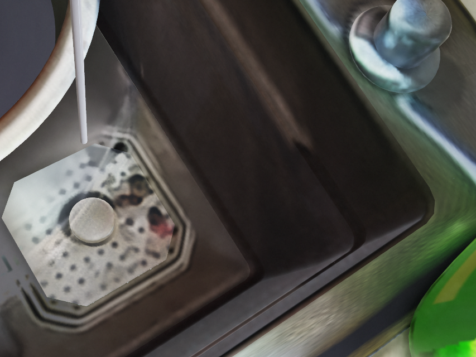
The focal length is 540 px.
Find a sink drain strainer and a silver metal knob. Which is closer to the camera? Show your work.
Sink drain strainer: at (78, 240), depth: about 39.4 cm
Silver metal knob: at (410, 39), depth: about 21.5 cm
Depths: 21.5 < 39.4
Closer to the camera: silver metal knob
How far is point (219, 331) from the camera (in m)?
0.29
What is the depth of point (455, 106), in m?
0.24
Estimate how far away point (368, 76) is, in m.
0.23
